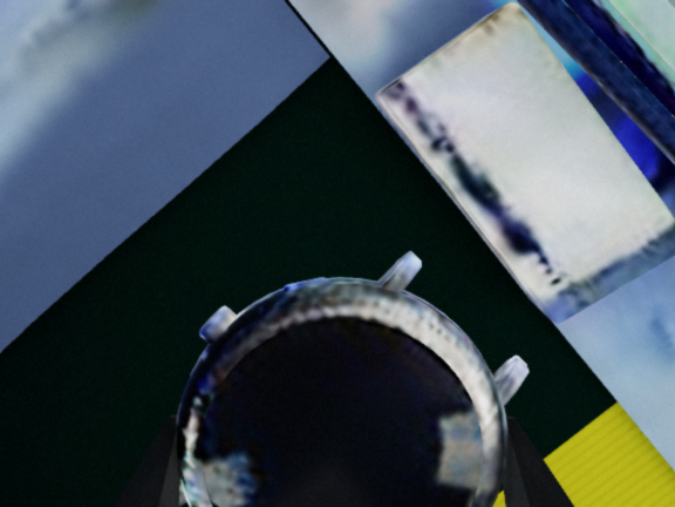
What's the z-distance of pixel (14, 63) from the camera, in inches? 7.9 inches
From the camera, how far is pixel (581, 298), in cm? 18.8 centimetres
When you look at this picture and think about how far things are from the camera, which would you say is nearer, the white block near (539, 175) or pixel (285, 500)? Pixel (285, 500)
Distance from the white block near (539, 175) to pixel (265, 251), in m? 0.064 metres
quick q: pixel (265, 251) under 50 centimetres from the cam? Yes
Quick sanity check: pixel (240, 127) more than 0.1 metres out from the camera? Yes
